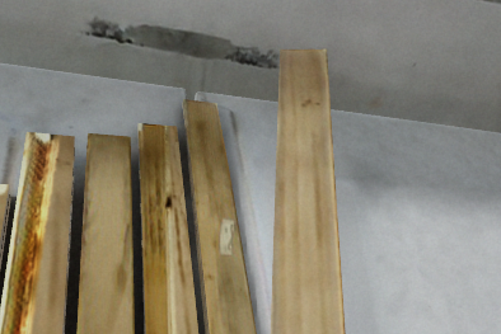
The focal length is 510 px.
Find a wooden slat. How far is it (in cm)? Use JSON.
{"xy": [237, 325], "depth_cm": 32.6}
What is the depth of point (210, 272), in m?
0.346
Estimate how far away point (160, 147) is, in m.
0.408
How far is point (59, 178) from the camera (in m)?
0.335
